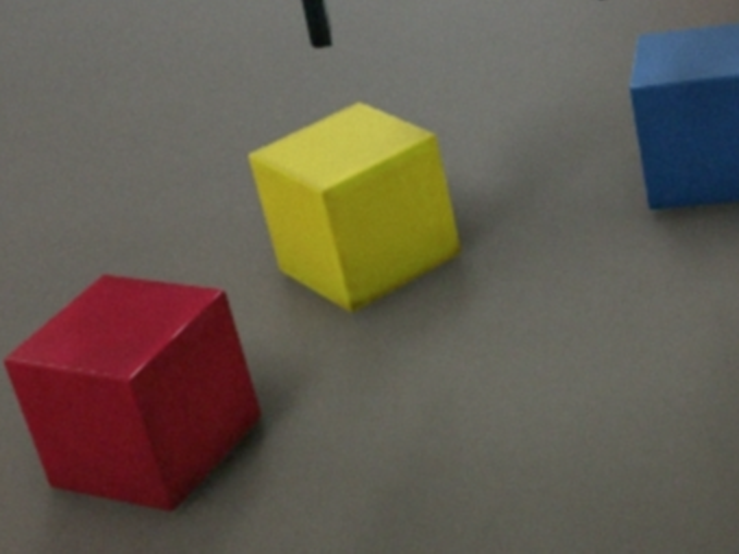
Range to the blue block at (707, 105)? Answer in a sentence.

The depth of the blue block at (707, 105) is 570 millimetres.

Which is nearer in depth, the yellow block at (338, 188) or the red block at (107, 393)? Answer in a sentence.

In the comparison between the yellow block at (338, 188) and the red block at (107, 393), the closer to the camera is the red block.

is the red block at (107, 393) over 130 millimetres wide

no

